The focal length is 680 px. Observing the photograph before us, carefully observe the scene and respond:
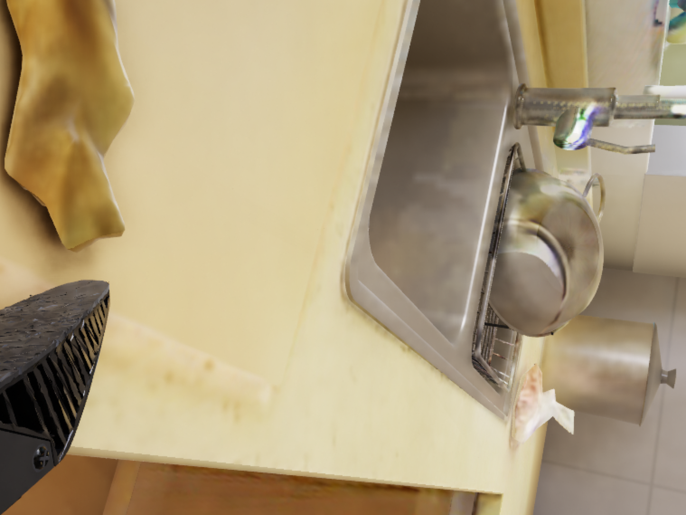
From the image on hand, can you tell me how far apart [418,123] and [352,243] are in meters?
0.46

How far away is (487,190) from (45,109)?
0.63 meters

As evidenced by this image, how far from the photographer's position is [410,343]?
0.50 m

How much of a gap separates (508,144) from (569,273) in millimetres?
177

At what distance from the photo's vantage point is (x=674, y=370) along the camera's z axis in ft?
4.29

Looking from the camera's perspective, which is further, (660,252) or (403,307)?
(660,252)

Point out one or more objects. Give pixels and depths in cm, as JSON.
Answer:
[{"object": "conical lid", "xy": [660, 377], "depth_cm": 130.2}]

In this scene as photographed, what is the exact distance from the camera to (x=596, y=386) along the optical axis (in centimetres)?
128.0

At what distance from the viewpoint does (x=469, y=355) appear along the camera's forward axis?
0.74 meters

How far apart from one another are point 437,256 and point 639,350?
0.70m

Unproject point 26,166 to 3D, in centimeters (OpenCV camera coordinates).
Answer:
(-7.9, -2.3, 16.9)

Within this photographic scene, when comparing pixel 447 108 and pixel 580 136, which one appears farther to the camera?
pixel 447 108

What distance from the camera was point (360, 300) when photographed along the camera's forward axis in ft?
1.30

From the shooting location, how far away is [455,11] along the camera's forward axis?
69.3cm

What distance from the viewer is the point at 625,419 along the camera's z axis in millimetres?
1301

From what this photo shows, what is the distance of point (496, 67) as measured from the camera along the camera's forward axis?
2.519 feet

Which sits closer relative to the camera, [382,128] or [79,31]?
[79,31]

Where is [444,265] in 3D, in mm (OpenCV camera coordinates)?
(110, 9, 739)
